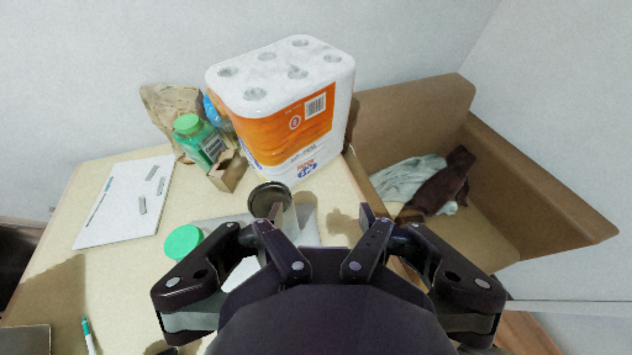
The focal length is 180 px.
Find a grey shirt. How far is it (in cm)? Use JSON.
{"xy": [386, 183], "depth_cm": 84.0}
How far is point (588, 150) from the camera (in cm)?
58.9
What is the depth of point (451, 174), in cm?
82.4
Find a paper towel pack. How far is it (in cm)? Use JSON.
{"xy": [280, 122], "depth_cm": 37.9}
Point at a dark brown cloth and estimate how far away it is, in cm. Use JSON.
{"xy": [453, 176], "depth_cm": 82.1}
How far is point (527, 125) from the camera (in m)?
0.710
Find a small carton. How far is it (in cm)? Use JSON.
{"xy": [221, 175], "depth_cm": 51.4}
